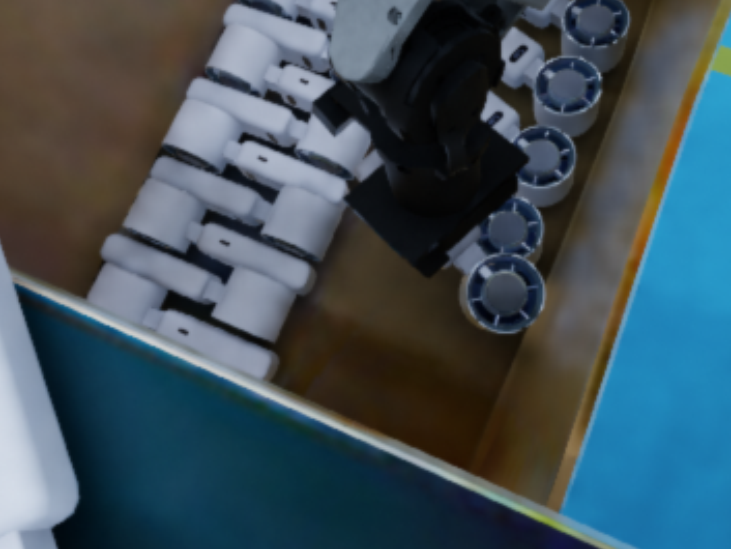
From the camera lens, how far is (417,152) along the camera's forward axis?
39.2cm

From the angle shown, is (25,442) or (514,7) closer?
(25,442)

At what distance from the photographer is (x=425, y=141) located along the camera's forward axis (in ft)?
1.155

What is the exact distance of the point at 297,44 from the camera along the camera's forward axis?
2.109 feet

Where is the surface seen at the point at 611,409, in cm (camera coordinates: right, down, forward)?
(29.9, 16.2, 88.5)

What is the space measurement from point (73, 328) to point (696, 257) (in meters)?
0.833

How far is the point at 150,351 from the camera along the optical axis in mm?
240

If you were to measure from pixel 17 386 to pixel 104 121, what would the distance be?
423mm

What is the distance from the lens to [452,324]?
2.062 feet

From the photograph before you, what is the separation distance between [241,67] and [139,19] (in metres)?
0.091

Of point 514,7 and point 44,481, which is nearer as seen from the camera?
point 44,481

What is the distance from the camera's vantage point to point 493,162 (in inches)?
17.93

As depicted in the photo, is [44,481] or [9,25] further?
[9,25]

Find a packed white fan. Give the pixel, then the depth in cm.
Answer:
(212,137), 63.2 cm

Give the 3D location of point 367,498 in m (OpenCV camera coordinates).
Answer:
(0.001, 0.066, 0.224)

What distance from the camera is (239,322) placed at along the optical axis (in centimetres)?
59.4

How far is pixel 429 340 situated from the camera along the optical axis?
0.629m

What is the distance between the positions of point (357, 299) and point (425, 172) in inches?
10.40
